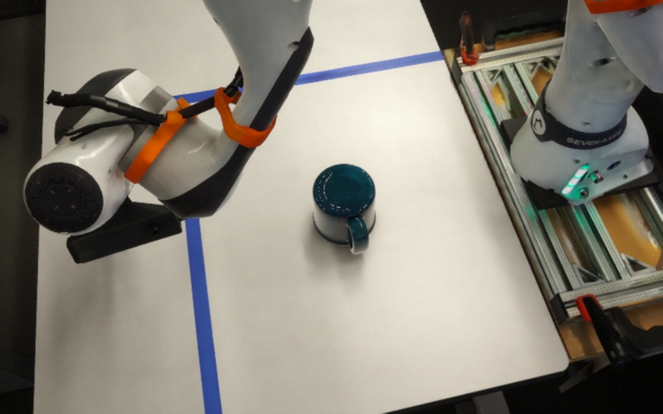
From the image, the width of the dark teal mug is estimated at 0.093 m.
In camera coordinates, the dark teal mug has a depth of 0.873 m.
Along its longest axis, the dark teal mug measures 0.132 m.
